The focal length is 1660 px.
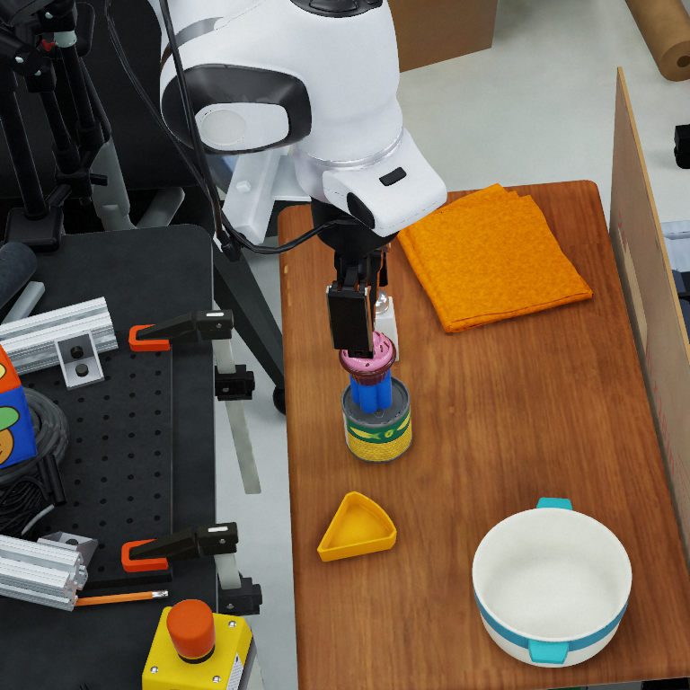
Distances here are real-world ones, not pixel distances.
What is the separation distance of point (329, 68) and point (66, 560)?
1.731ft

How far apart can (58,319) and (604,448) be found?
0.553m

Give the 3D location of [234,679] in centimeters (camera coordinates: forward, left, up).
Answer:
(138.1, 9.2, -27.9)

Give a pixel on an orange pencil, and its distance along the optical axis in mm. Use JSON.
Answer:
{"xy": [155, 596], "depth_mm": 1485}

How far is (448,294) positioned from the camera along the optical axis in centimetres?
167.4

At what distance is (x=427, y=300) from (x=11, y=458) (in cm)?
45.0

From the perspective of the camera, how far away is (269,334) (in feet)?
8.369

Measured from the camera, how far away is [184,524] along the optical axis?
1.543 m

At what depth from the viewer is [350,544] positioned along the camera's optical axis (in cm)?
149.0

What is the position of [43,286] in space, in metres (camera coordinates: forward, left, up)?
(1.748, 0.318, 0.062)

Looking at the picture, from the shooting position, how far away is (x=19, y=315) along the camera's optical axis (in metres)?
1.706

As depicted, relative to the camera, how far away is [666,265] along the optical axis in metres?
1.462

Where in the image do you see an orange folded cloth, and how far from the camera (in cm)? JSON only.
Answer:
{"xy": [501, 243], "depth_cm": 171.8}

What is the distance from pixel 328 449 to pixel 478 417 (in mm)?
147

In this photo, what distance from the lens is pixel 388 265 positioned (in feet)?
5.657

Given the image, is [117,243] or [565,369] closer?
[565,369]

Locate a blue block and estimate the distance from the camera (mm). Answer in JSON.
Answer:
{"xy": [369, 398], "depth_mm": 1504}

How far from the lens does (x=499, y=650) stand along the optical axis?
1412 millimetres

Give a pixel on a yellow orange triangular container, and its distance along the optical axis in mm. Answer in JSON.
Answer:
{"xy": [361, 528], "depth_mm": 1500}

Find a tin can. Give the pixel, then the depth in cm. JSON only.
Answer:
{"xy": [394, 441], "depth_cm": 153.5}

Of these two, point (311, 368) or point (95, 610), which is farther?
point (311, 368)
